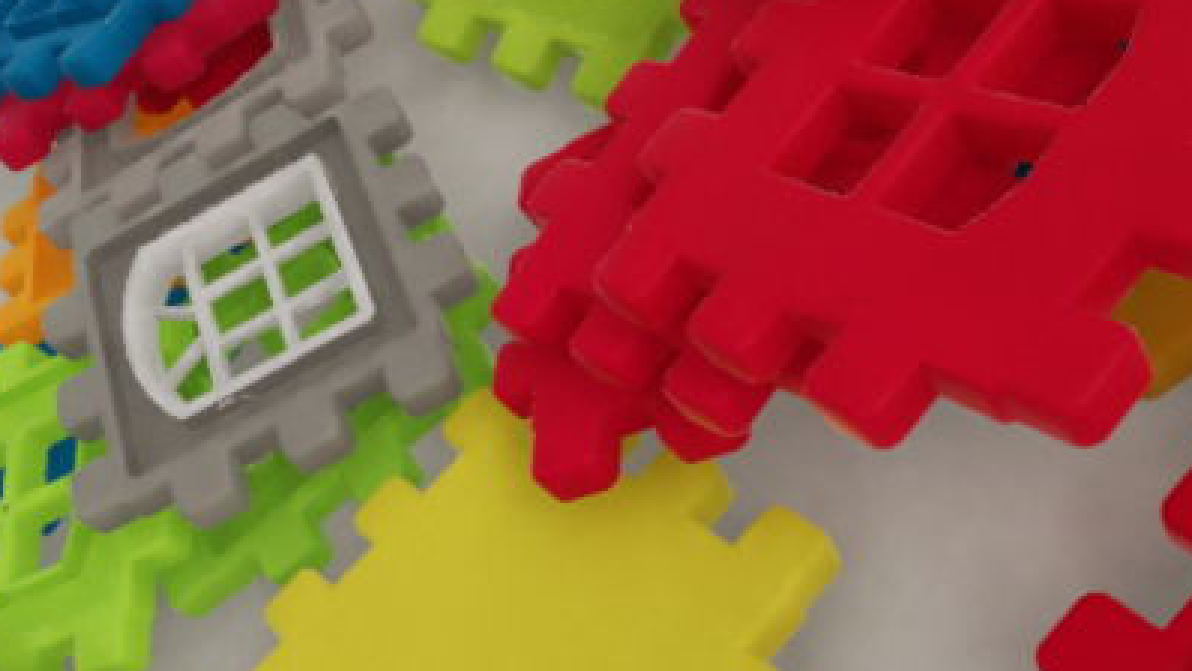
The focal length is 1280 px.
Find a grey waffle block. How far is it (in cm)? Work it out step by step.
Location: (214, 217)
Endpoints: (56, 415), (442, 212)
Apparent span = sqrt((442 - 56)^2 + (415 - 212)^2) = 436 px
Real span ≈ 5.5 cm
Distance = focal length * real span / apparent span = 1280 * 5.5 / 436 = 16.1 cm
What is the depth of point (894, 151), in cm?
10.3
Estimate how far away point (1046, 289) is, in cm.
8.7
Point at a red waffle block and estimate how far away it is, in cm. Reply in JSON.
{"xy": [1016, 342], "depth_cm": 8.6}
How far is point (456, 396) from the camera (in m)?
0.146
